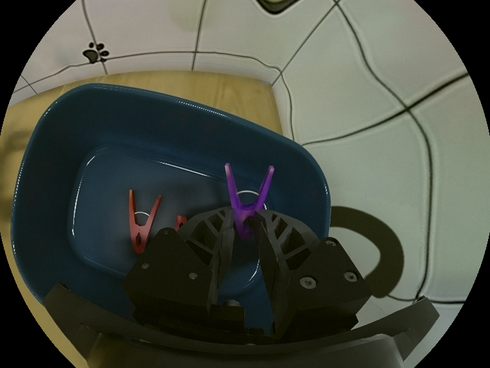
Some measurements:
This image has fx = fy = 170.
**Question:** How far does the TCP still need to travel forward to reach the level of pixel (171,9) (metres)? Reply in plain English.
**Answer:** The fingertips would draw even with pixel (171,9) after a forward move of 0.028 metres.

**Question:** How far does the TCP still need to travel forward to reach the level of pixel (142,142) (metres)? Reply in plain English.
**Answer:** The fingertips would draw even with pixel (142,142) after a forward move of 0.026 metres.

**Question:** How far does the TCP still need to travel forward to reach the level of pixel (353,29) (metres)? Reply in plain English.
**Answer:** The fingertips would draw even with pixel (353,29) after a forward move of 0.008 metres.

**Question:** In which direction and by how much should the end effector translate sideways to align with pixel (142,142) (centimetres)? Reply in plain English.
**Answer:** To be in line with pixel (142,142), the fingertips should slide 9.0 centimetres left.

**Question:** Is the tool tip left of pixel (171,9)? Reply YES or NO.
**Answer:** NO

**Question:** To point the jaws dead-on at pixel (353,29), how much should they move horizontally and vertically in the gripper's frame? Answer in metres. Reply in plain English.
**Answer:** To line the gripper up with pixel (353,29) in its own frame, it should move 0.087 metres right and 0.155 metres up.

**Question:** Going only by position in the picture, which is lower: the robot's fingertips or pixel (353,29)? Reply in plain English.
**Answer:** In the picture, the robot's fingertips appear lower than pixel (353,29).

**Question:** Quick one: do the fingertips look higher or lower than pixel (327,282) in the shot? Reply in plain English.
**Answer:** The fingertips are higher in the shot.

